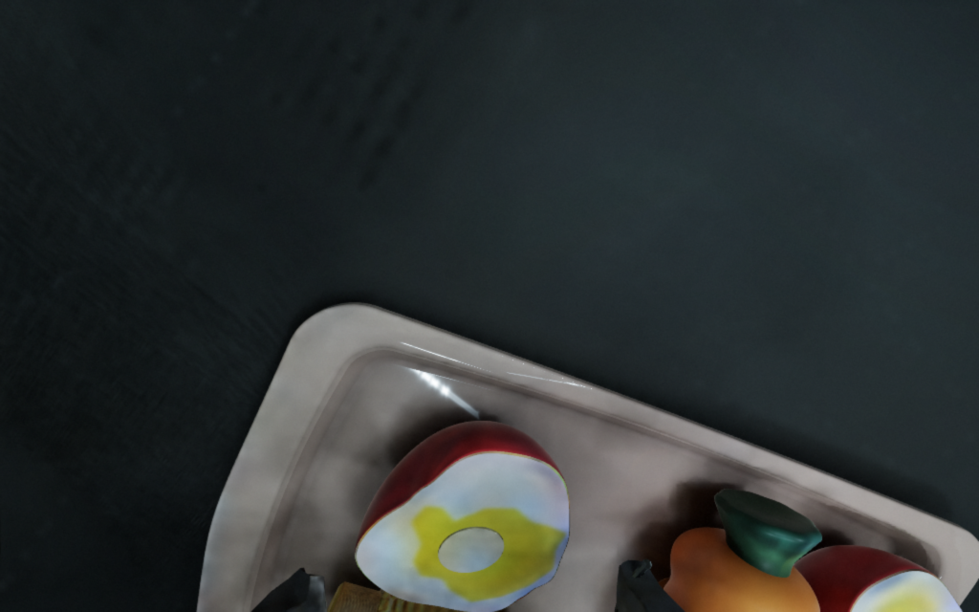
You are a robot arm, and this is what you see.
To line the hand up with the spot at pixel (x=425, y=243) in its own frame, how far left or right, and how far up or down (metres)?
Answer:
Left by 0.013m, up by 0.072m
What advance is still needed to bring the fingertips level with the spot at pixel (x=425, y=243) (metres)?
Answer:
Approximately 0.032m
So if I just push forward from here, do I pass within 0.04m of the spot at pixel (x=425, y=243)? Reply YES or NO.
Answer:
NO
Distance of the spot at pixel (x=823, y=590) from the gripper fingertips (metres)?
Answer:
Approximately 0.100m
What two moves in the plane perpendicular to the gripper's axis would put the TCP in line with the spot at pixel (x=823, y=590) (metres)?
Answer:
Right by 0.096m, down by 0.022m
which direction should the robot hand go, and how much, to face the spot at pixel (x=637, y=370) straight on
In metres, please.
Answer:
Right by 0.046m, up by 0.035m
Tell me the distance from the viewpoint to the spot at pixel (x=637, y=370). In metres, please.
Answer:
Approximately 0.115m
